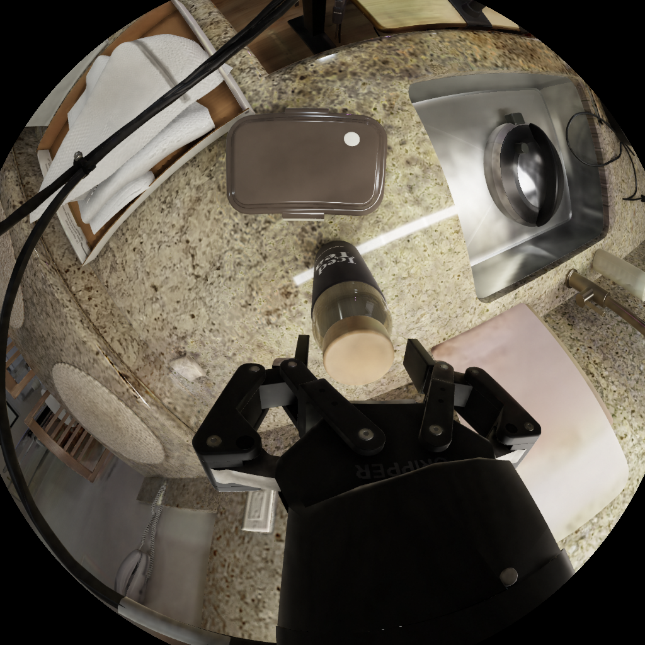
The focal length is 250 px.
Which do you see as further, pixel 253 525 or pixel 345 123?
pixel 253 525

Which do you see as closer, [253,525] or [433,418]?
[433,418]

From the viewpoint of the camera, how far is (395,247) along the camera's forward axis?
34.8 centimetres

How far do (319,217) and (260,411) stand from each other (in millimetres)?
228

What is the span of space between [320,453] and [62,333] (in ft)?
1.812

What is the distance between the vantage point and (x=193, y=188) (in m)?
0.293

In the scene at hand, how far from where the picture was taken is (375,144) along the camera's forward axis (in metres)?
0.212

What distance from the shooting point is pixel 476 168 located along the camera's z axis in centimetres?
38.8

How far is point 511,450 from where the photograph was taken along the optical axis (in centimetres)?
7.2

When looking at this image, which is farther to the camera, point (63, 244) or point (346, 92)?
point (63, 244)

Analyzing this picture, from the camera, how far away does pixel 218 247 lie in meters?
0.343

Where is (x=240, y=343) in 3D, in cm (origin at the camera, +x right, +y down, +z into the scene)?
(-15.0, 3.9, 43.5)

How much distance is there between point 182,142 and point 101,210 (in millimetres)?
174

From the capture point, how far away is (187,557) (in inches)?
12.84

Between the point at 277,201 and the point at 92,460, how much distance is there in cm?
196.5

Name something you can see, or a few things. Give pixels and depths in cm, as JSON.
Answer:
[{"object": "food container", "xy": [350, 178], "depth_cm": 23.3}, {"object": "pale cylinder", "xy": [594, 265], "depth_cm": 32.3}, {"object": "round placemat", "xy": [74, 389], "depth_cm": 36.3}, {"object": "chair", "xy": [92, 477], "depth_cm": 64.8}]

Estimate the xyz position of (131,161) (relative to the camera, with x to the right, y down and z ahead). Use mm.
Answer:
(-259, -218, 209)

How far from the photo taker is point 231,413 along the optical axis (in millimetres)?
84
